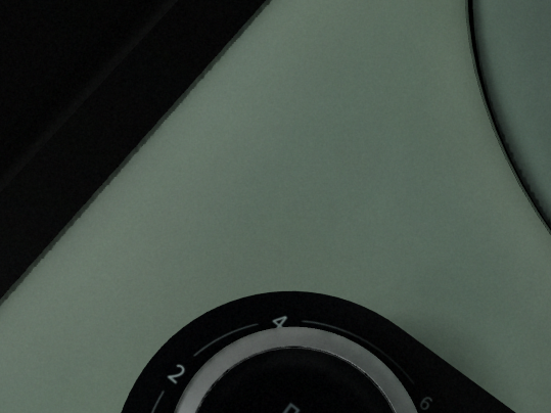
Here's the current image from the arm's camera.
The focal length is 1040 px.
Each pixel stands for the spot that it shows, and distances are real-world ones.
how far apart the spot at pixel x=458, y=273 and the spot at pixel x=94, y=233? 56 millimetres
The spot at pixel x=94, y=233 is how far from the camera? 161 millimetres
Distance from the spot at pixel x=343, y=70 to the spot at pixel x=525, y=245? 40 millimetres
